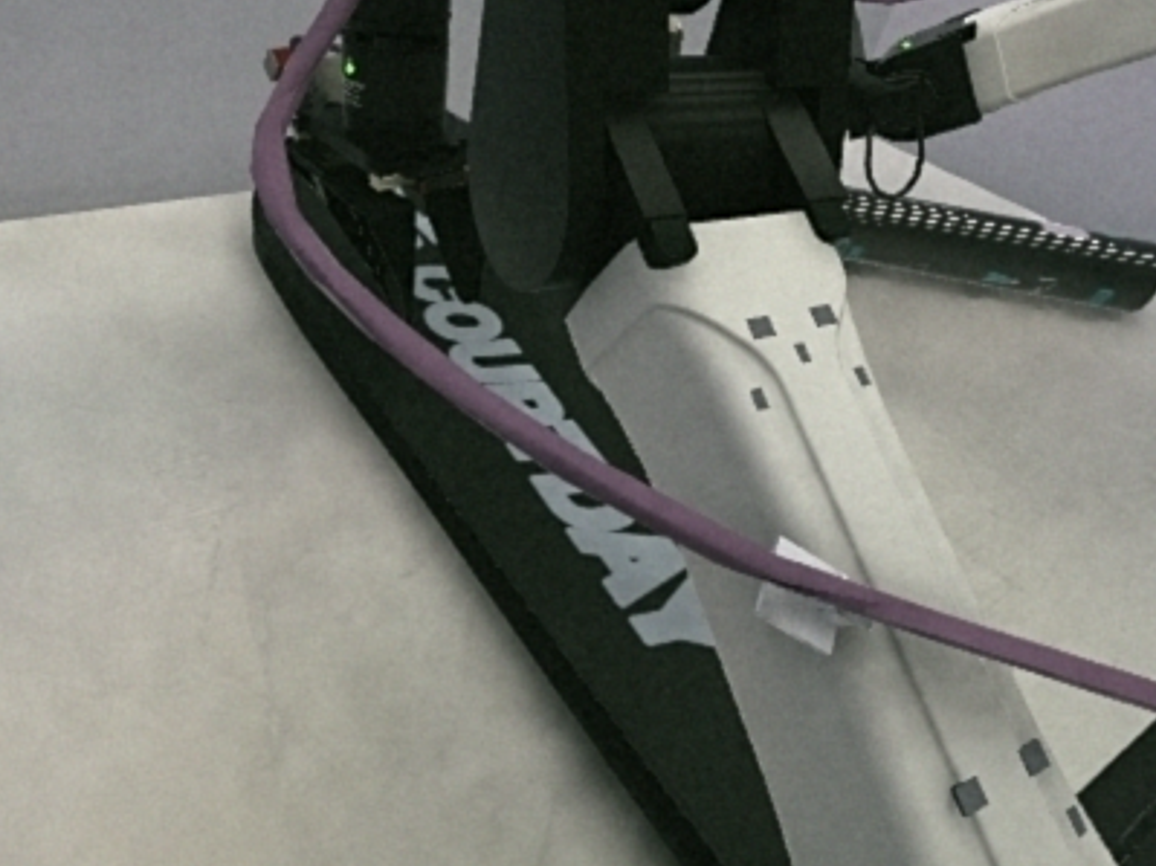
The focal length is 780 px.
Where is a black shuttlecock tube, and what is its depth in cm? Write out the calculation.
Location: (1122, 265)
Edge pixels: (995, 286), (1008, 214)
Span in the image = √((1008 - 995)² + (286 - 214)²) = 73 px
Real span ≈ 6.6 cm
Depth = focal length × real span / span in the image = 780 × 6.6 / 73 = 70.5 cm
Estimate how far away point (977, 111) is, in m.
0.484
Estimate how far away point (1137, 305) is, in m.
0.717
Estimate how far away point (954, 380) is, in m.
0.617
